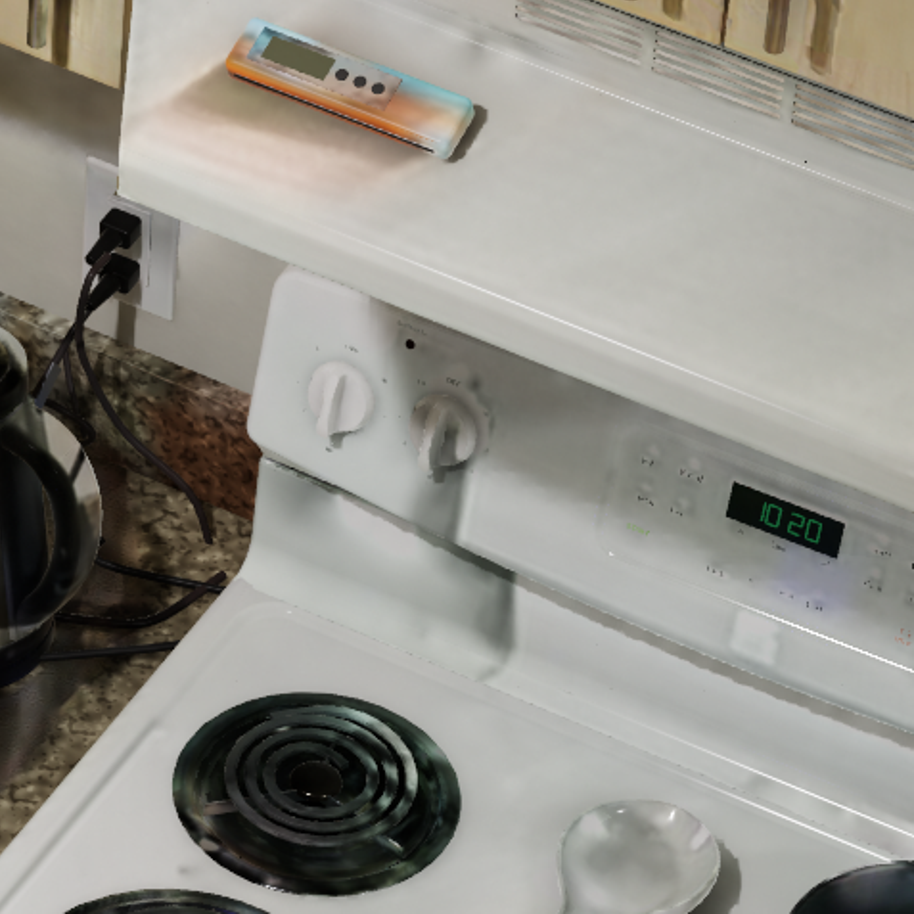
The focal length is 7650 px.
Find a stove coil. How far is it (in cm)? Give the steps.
Position in the image: (309, 780)
Edge pixels: (228, 755), (415, 795)
Size in the image = √((415 - 228)² + (795 - 755)²) = 191 px
True size ≈ 12.5 cm
Distance = focal length × true size / size in the image = 7650 × 12.5 / 191 = 500.7 cm
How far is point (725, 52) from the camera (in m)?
4.396
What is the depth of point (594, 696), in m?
5.054
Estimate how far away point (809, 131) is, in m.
4.393
